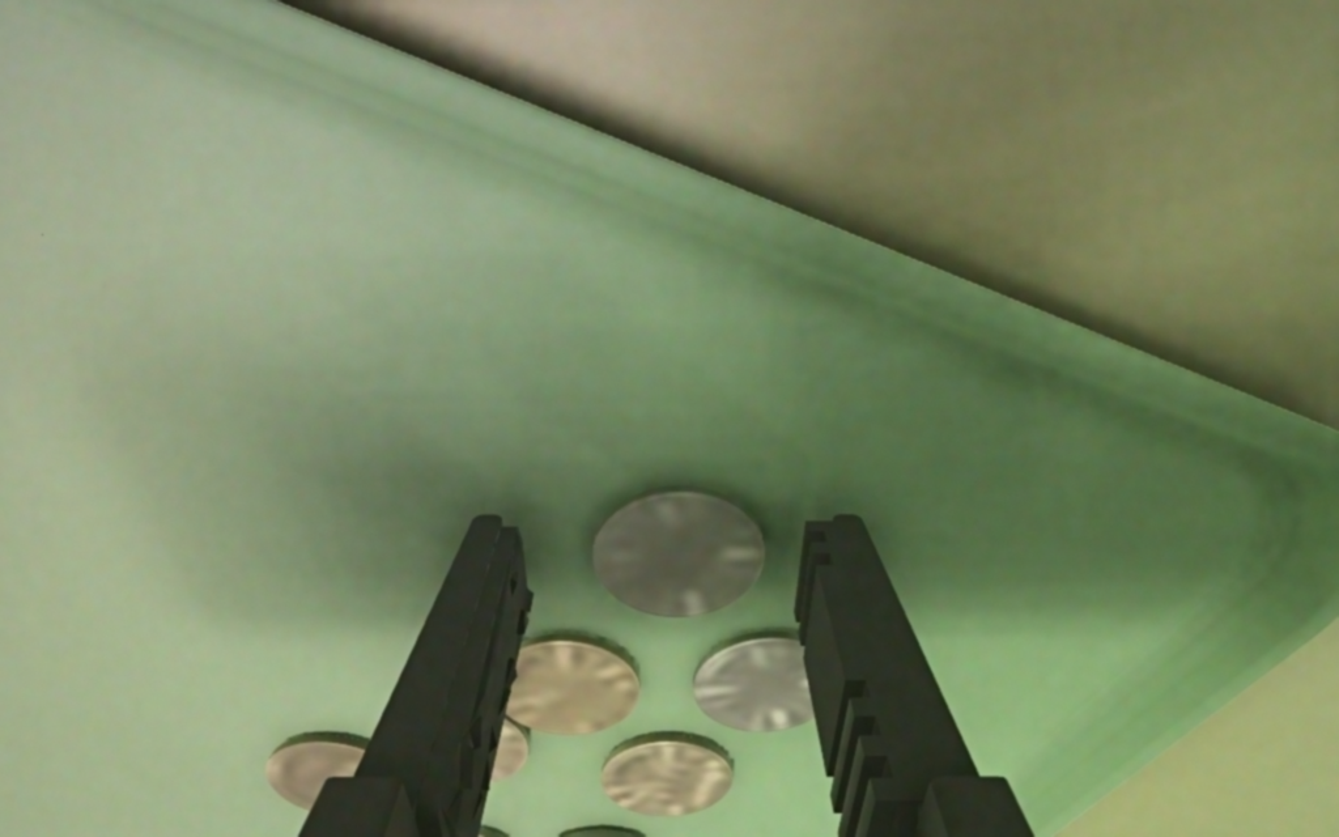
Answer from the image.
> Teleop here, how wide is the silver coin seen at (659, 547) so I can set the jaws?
about 2.4 cm
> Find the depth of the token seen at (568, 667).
about 11.2 cm
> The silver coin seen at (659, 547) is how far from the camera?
about 9.9 cm
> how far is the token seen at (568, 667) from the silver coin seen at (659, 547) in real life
about 2.9 cm
